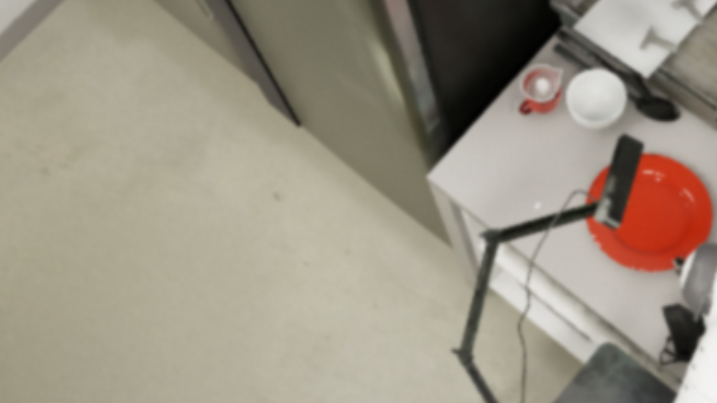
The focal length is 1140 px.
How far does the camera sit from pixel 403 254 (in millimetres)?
3467

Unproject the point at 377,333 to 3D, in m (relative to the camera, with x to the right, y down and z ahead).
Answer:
(0.058, 0.393, 3.401)

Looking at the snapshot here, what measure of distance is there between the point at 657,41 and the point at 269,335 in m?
1.563

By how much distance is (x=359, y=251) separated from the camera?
349.8cm

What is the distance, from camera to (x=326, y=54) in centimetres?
252.9

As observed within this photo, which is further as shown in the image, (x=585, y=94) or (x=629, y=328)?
(x=585, y=94)

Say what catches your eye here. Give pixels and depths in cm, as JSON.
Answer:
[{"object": "black turner", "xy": [642, 91], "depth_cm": 248.6}, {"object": "grey tray", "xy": [716, 56], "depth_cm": 245.1}]

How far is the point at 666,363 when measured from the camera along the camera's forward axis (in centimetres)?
225.3

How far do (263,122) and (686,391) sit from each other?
226.6 centimetres

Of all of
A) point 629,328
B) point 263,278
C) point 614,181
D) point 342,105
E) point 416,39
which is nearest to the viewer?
point 614,181

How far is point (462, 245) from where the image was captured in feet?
9.563

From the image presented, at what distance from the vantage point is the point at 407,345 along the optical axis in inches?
132.79

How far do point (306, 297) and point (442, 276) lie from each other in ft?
1.373

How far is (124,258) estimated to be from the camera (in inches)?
143.26

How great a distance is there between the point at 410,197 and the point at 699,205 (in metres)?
0.979

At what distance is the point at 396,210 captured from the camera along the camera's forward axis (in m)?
3.519

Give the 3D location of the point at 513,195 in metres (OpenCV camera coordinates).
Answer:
(0.340, -0.012, 2.488)

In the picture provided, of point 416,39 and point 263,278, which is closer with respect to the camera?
point 416,39
